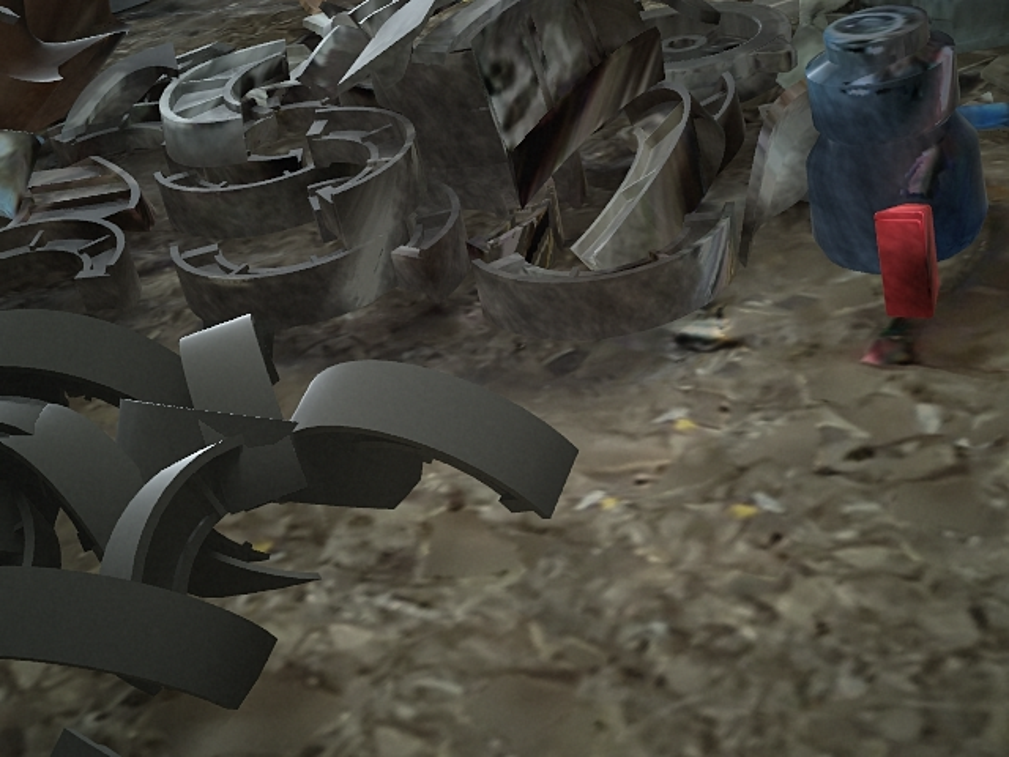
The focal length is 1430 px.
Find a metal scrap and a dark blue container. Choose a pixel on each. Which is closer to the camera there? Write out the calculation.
Metal scrap: pixel (598, 48), depth ≈ 74.2 cm
Dark blue container: pixel (872, 141), depth ≈ 61.4 cm
Depths: 61.4 < 74.2
Closer to the camera: dark blue container
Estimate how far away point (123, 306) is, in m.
0.758
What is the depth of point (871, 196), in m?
0.622
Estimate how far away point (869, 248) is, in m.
0.636
